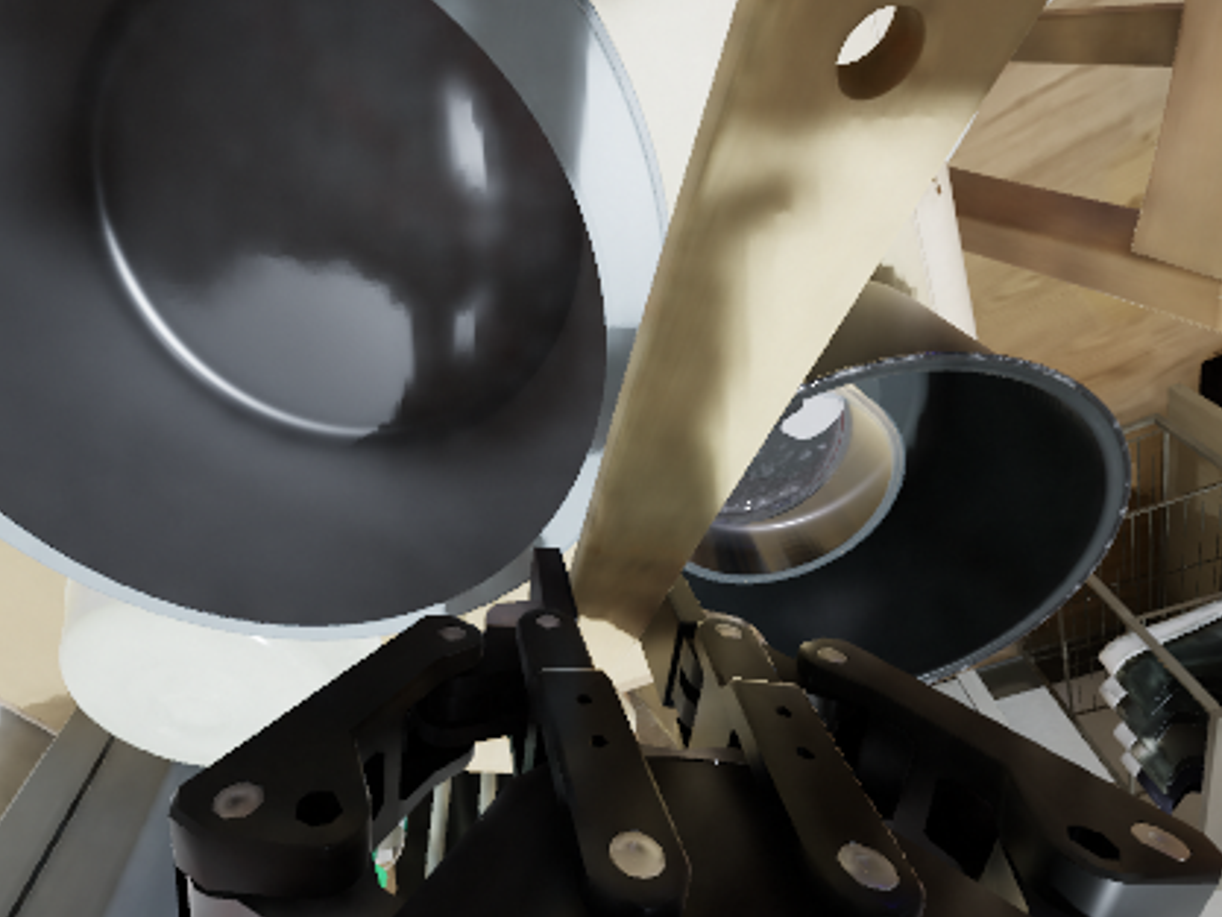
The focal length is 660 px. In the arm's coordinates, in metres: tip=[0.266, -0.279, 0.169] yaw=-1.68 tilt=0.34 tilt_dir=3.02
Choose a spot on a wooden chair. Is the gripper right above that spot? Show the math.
Wooden chair: at (1214, 188)
Spot straight below the gripper: (559, 298)
Gap right in the picture ≈ 0.284 m
Gap up in the picture ≈ 0.077 m
Picture right, in the arm's axes = (cos(yaw), sin(yaw)) = (cos(-1.68), sin(-1.68)) = (-0.109, -0.994)
Picture up, in the arm's axes = (-sin(yaw), cos(yaw)) = (0.994, -0.109)
Move = gap right × picture right + gap up × picture up = 0.284 × (-0.109, -0.994) + 0.077 × (0.994, -0.109) = (0.046, -0.291) m
Target = tip + move = (0.266, -0.279) + (0.046, -0.291) = (0.312, -0.570) m
Distance to move = √(0.046² + (-0.291)²) = 0.295 m
Lined up (within 0.02 m)? 0.295 ≥ 0.02, so no
